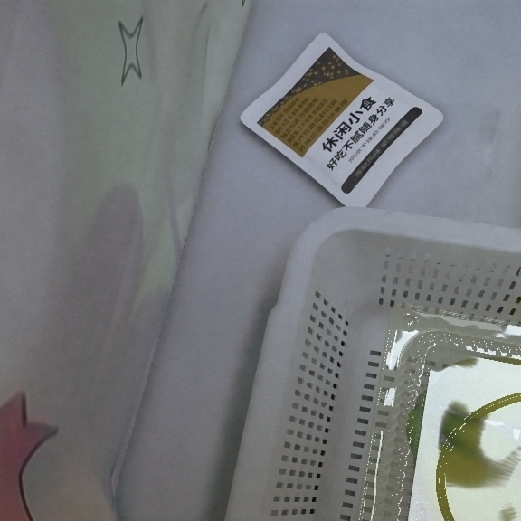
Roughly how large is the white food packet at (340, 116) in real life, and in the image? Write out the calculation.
Real span: about 11.5 cm
Opposite edges: (286, 72), (398, 163)
Span in the image = sqrt((398 - 286)^2 + (163 - 72)^2) = 144 px
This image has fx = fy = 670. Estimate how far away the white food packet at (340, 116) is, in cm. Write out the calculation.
Depth = focal length * real span / span in the image = 670 * 11.5 / 144 = 53.5 cm
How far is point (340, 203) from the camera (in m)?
0.497
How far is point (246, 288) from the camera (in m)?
0.487
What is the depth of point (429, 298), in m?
0.469
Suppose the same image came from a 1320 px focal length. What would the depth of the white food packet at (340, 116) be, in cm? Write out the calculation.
Depth = focal length * real span / span in the image = 1320 * 11.5 / 144 = 105.4 cm
